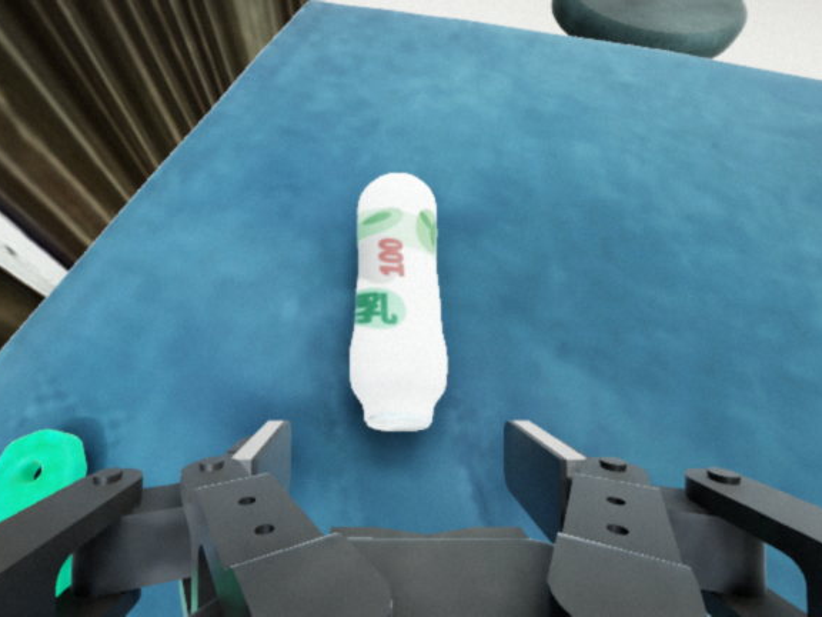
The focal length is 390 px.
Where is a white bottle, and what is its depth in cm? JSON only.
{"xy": [393, 362], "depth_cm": 12.6}
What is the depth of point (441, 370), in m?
0.132
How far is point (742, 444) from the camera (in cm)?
15.0
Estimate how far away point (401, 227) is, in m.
0.154
